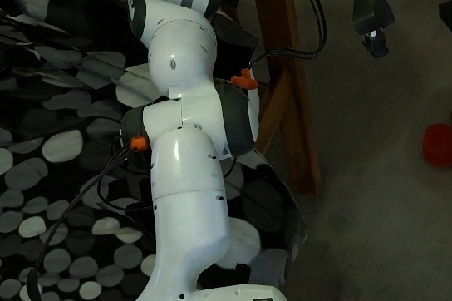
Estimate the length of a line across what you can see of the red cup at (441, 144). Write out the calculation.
Real size: about 11.9 cm
Endpoints: (441, 123), (441, 166)
Size in the image = 166 - 123 = 43 px
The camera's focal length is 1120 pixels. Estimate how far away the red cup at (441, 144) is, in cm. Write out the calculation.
Distance from the camera = focal length * real size / size in the image = 1120 * 11.9 / 43 = 310.0 cm
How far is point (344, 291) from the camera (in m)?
2.934
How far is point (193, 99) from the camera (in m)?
1.742
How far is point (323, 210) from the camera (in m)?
3.064
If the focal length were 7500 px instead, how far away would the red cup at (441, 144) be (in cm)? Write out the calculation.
Distance from the camera = focal length * real size / size in the image = 7500 * 11.9 / 43 = 2075.6 cm
